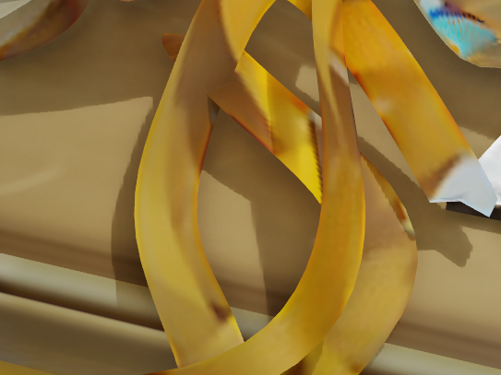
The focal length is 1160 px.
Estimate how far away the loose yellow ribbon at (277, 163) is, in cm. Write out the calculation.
Real span ≈ 8.8 cm
Edges: (140, 163), (479, 163)
Apparent span = 479 − 140 = 339 px
Depth = focal length × real span ÷ apparent span = 1160 × 8.8 ÷ 339 = 30.1 cm
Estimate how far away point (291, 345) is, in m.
0.264
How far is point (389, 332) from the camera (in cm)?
27.9
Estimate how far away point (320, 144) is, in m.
0.314
